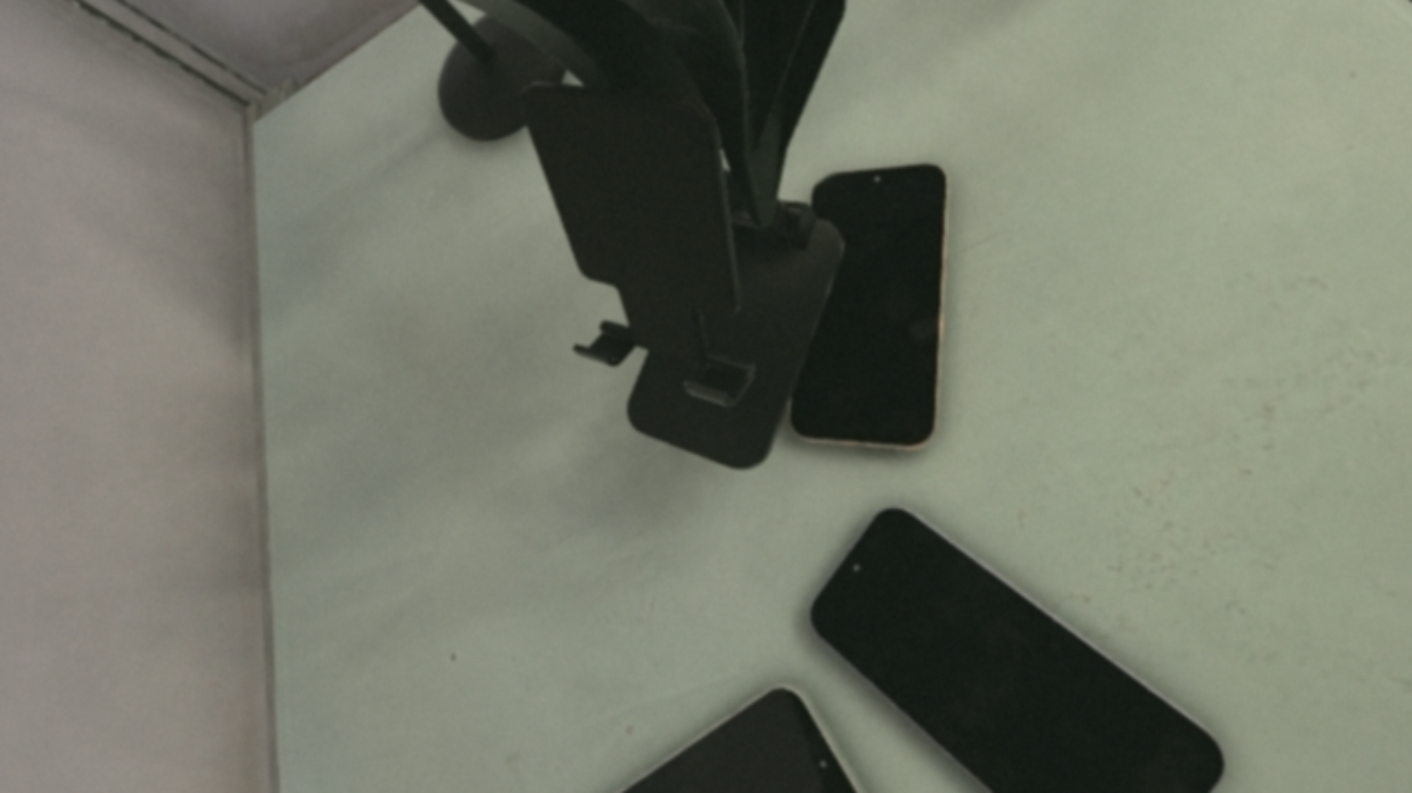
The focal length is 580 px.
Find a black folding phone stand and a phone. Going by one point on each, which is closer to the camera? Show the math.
Black folding phone stand: at (744, 292), depth ≈ 25.5 cm
Phone: at (989, 714), depth ≈ 23.1 cm
Depths: 23.1 < 25.5
Closer to the camera: phone
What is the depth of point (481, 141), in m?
0.43
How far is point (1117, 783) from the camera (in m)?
0.21
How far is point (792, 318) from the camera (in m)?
0.24
